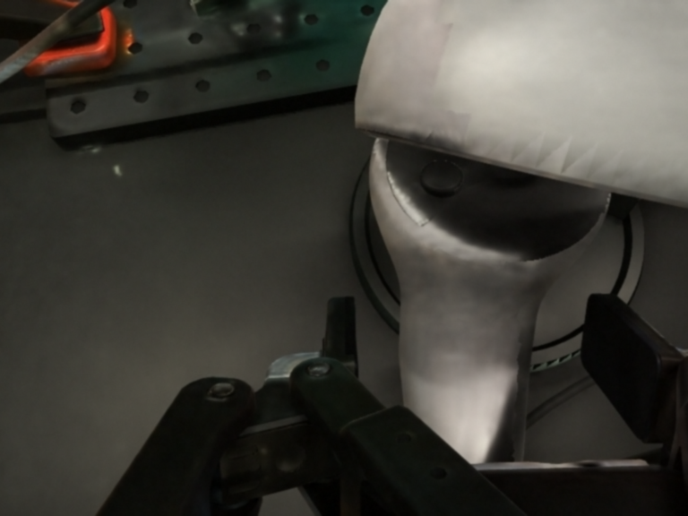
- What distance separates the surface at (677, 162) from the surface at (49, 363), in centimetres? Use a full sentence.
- The Euclidean distance from the surface at (677, 162) to the surface at (49, 363) measures 20.8 centimetres.
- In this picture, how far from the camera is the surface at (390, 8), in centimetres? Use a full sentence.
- The surface at (390, 8) appears at a camera distance of 11.1 centimetres.
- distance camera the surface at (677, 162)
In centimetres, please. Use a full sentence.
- From the lens, the surface at (677, 162) is about 8.6 centimetres away.
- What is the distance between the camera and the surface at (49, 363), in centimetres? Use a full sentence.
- In this image, the depth of the surface at (49, 363) is roughly 21.4 centimetres.
